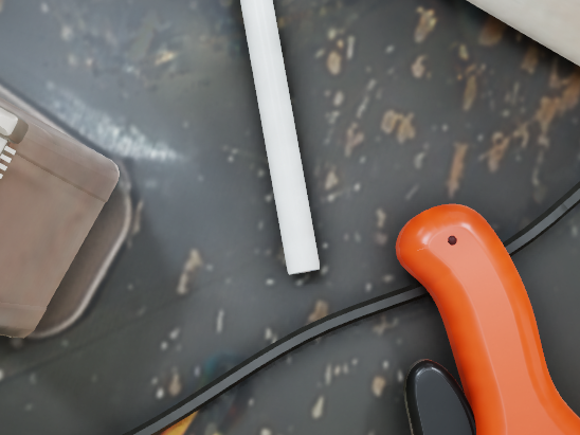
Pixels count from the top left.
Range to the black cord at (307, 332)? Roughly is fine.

Approximately 30 cm

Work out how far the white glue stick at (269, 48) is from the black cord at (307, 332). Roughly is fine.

Approximately 9 cm

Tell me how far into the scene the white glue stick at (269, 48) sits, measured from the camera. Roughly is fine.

Approximately 30 cm

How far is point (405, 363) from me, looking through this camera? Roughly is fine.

Approximately 30 cm

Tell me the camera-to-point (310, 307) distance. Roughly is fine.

Approximately 30 cm

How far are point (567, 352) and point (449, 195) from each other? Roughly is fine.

Approximately 6 cm

